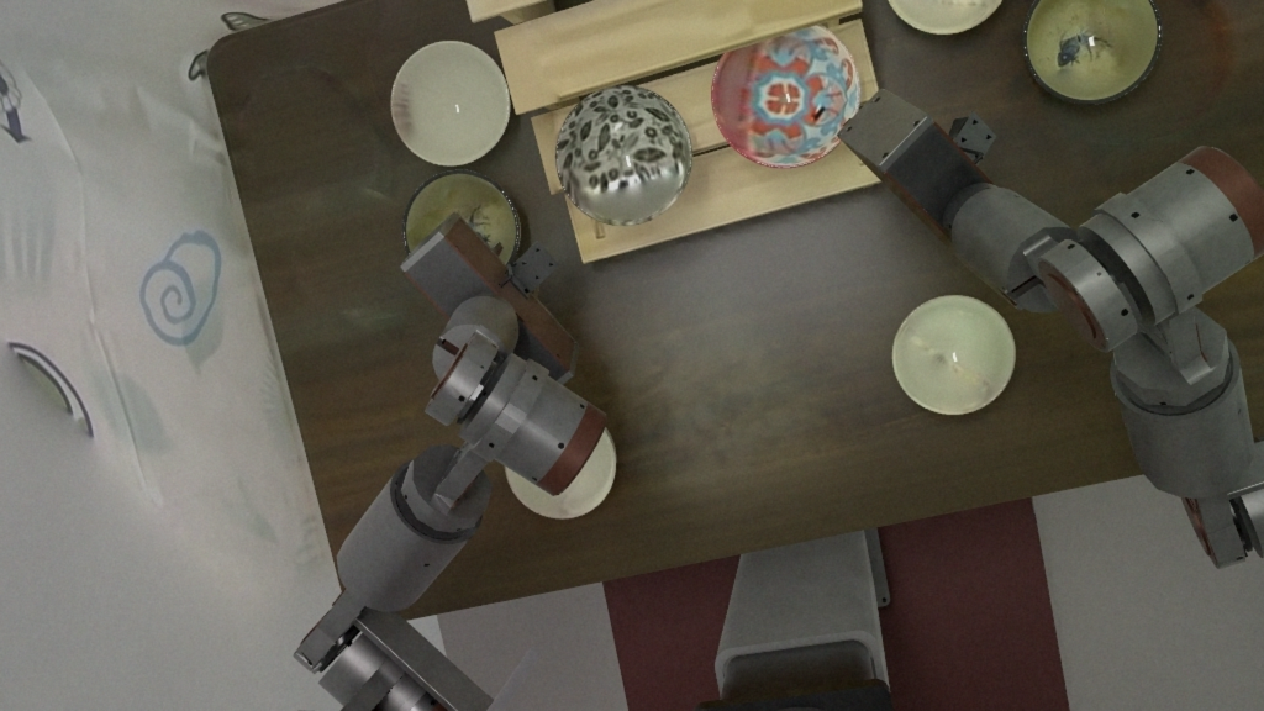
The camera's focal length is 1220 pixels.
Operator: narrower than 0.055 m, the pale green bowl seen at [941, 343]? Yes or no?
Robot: No.
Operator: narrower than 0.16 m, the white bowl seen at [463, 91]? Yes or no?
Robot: Yes.
